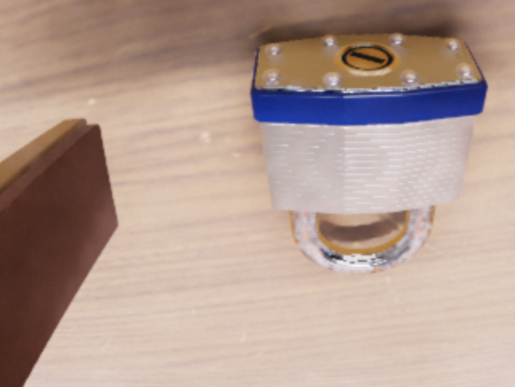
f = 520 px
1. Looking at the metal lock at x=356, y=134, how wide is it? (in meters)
0.047
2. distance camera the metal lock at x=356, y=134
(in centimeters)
11.1
